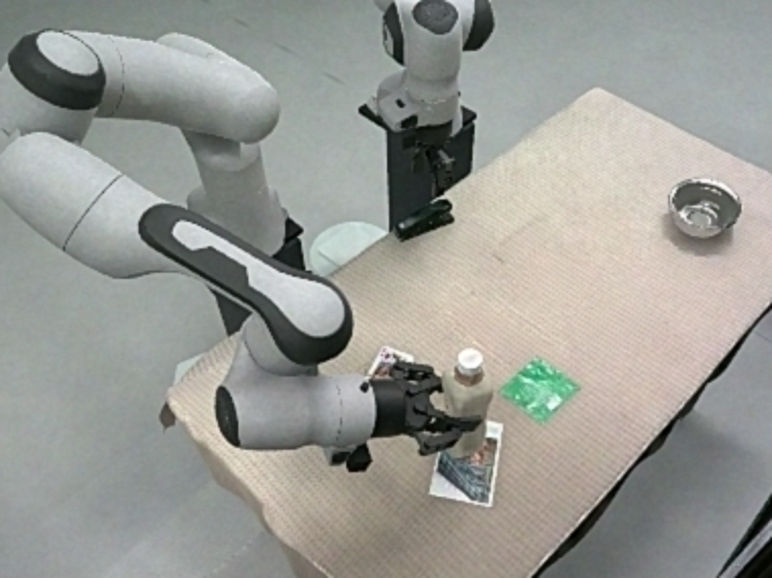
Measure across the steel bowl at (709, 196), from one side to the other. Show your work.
Actual size ≈ 10.0 cm
Edge pixels: (705, 179), (705, 229)
Size in the image = 229 - 179 = 50 px
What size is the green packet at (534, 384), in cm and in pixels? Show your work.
Actual size ≈ 8.8 cm
Edge pixels: (520, 370), (558, 408)
Size in the image = √((558 - 520)² + (408 - 370)²) = 54 px
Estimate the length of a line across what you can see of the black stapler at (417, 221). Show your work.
Actual size ≈ 12.0 cm
Edge pixels: (393, 232), (451, 208)
Size in the image = √((451 - 393)² + (232 - 208)²) = 63 px
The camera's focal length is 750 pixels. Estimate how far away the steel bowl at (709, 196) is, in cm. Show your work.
Distance from the camera = focal length · actual size / size in the image = 750 · 10.0 / 50 = 150.0 cm
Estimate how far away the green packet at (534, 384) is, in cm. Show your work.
Distance from the camera = focal length · actual size / size in the image = 750 · 8.8 / 54 = 122.2 cm
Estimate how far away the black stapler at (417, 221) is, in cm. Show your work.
Distance from the camera = focal length · actual size / size in the image = 750 · 12.0 / 63 = 142.9 cm
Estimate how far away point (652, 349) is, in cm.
125.5
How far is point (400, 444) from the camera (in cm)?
114.4
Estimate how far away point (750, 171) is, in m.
1.54
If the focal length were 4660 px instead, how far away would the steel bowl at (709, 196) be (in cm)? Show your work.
Distance from the camera = focal length · actual size / size in the image = 4660 · 10.0 / 50 = 932.0 cm
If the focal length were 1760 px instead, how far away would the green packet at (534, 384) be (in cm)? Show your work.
Distance from the camera = focal length · actual size / size in the image = 1760 · 8.8 / 54 = 286.8 cm
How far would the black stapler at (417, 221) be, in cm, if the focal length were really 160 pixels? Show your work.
Distance from the camera = focal length · actual size / size in the image = 160 · 12.0 / 63 = 30.5 cm
